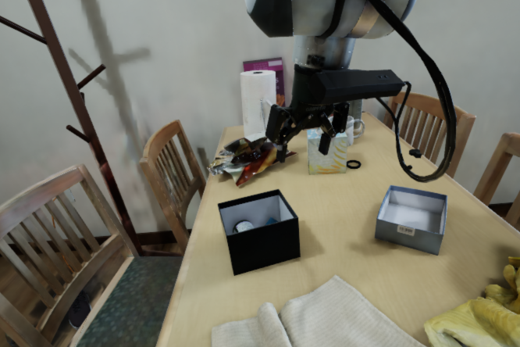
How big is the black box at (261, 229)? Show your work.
Physical span ≈ 15.2 cm
Endpoints: (224, 239), (298, 221)
Apparent span = √((298 − 224)² + (239 − 221)²) = 76 px
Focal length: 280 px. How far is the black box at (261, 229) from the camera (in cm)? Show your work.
Depth = focal length × physical span ÷ apparent span = 280 × 15.2 ÷ 76 = 56.0 cm
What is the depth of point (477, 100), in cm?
143.1
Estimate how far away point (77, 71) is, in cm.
139.7
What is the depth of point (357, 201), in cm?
77.8
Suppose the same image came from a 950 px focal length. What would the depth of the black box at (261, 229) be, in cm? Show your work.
Depth = focal length × physical span ÷ apparent span = 950 × 15.2 ÷ 76 = 190.0 cm
